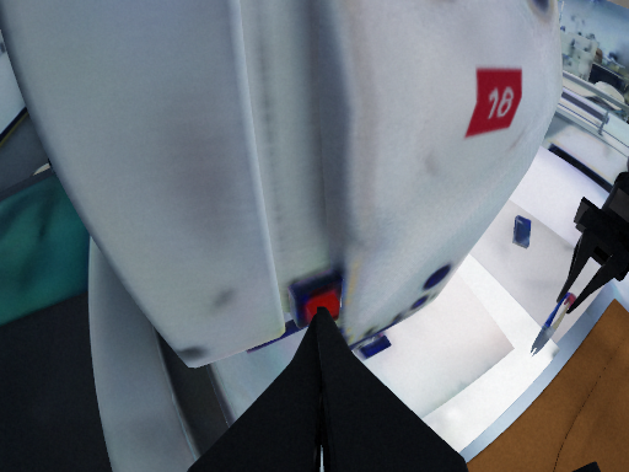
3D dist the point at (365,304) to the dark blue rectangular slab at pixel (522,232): 0.336m
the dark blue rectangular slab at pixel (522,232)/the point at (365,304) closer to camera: The point at (365,304)
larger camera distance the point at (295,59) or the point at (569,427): The point at (569,427)
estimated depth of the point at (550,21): 0.075m
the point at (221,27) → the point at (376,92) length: 0.033m
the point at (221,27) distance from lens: 0.049m
